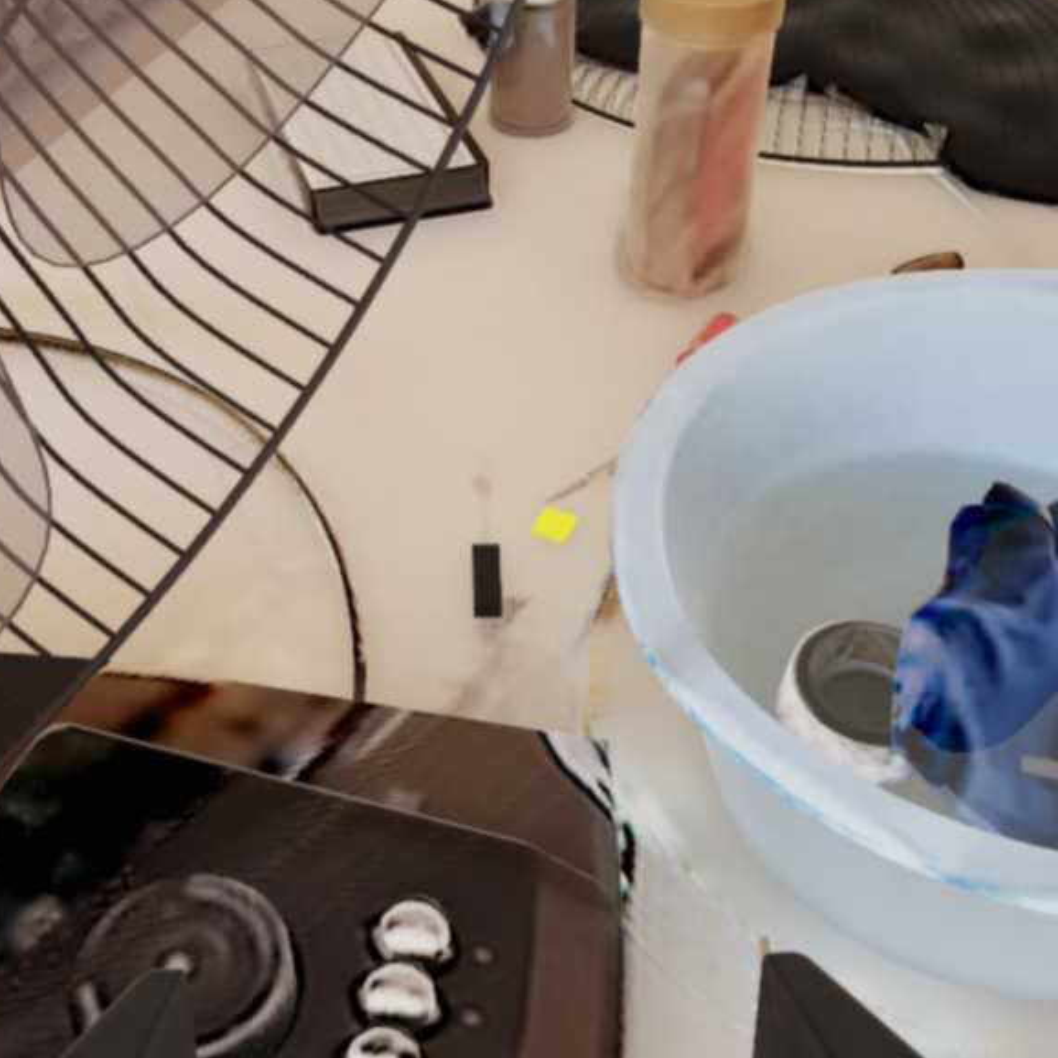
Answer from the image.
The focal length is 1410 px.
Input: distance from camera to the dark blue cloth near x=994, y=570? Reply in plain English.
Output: Roughly 45.9 centimetres.
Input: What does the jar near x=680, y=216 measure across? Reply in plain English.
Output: 6.1 centimetres
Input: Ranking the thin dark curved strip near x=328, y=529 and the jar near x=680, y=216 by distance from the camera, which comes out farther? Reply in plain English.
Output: The jar is more distant.
